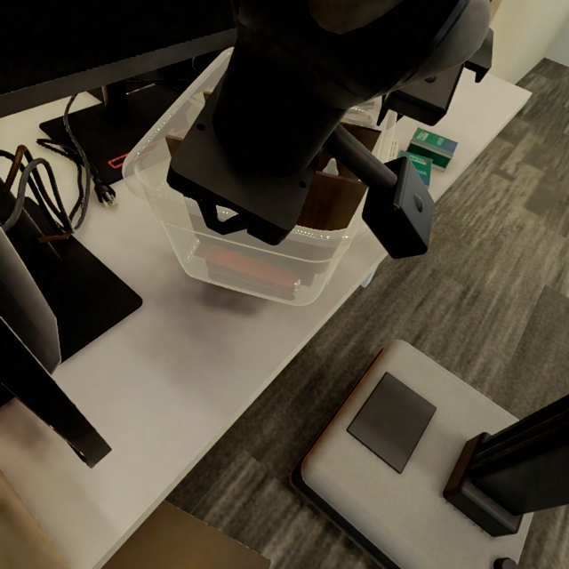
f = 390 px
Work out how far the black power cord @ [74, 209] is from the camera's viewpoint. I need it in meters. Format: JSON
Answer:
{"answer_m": 0.489}
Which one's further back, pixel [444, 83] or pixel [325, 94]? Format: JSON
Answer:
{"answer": "pixel [444, 83]"}
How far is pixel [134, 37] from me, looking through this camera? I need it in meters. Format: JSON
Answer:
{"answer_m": 0.478}
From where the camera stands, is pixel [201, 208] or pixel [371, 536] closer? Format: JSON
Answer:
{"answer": "pixel [201, 208]"}
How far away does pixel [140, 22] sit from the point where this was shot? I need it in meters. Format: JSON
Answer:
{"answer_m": 0.473}
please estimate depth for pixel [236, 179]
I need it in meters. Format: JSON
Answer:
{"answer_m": 0.187}
